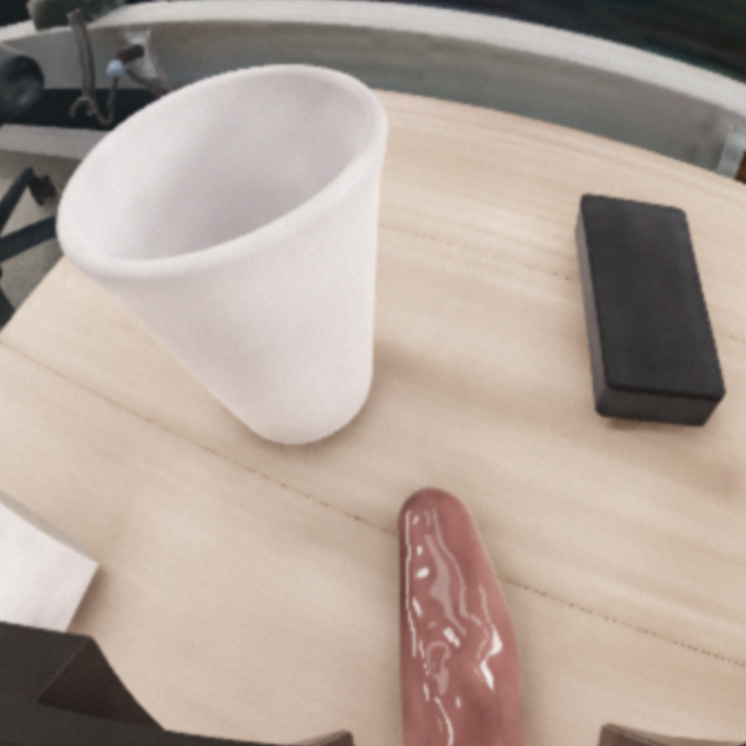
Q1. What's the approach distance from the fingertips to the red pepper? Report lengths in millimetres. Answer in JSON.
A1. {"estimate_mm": 40}

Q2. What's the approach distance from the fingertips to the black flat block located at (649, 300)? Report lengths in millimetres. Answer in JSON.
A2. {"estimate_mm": 149}

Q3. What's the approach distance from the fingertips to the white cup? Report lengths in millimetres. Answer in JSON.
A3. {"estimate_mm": 126}

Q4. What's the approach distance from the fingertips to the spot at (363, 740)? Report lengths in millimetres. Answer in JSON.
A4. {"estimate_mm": 35}

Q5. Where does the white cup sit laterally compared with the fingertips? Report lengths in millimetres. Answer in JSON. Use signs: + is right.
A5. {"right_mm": -100}

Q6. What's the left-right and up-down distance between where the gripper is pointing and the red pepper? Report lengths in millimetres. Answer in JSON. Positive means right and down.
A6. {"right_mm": -7, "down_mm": -8}

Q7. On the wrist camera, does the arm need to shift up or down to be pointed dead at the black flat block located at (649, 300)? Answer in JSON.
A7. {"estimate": "up"}

